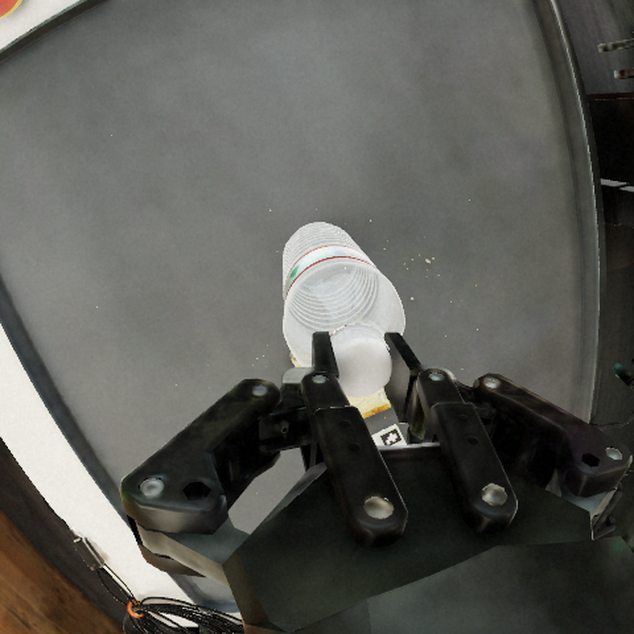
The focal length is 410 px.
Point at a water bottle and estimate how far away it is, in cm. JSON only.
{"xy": [349, 279], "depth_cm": 17.9}
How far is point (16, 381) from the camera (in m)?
0.41
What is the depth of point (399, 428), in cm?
41.9
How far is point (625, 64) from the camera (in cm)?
82.4
